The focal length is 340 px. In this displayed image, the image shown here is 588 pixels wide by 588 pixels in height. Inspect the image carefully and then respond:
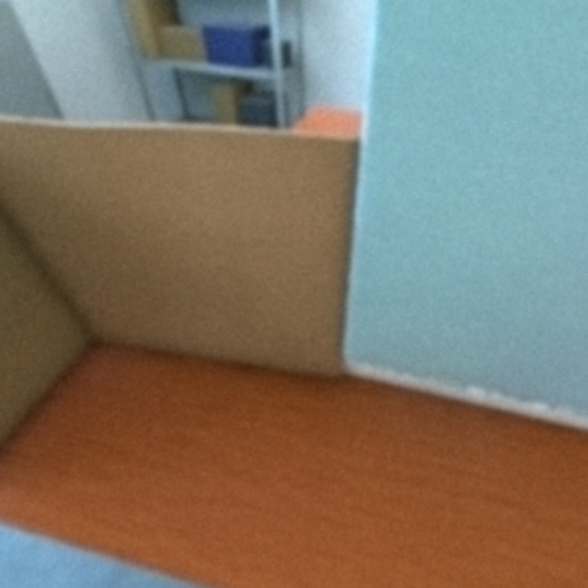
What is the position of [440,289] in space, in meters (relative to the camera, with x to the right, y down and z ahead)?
(0.079, -0.002, 0.170)

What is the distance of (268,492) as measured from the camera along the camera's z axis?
21.0 centimetres

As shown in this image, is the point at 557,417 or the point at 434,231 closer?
the point at 434,231

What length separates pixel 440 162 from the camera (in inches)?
5.23

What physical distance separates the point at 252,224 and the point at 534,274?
0.481ft

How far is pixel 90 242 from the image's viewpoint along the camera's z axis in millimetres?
239

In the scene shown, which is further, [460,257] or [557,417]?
[557,417]

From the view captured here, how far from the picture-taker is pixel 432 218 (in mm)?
148

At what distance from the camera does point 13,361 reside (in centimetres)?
25.7

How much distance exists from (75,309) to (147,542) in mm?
182

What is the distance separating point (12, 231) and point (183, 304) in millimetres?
110

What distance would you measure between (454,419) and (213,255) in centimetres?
20.6

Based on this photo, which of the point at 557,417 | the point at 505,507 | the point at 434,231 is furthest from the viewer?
the point at 557,417

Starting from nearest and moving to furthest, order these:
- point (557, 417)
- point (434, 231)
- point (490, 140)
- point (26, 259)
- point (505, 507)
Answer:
1. point (490, 140)
2. point (434, 231)
3. point (505, 507)
4. point (557, 417)
5. point (26, 259)

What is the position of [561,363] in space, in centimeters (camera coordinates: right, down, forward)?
(15.6, 4.0, 17.2)

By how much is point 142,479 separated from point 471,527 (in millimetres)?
207

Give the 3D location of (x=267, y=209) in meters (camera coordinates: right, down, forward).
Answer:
(-0.011, -0.044, 0.187)

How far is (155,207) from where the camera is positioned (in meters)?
0.206

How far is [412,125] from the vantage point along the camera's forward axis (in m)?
0.129

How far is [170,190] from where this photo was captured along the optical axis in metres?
0.196

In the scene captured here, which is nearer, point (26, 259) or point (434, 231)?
point (434, 231)

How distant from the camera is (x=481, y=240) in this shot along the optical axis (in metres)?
0.146

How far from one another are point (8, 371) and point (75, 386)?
0.042 metres
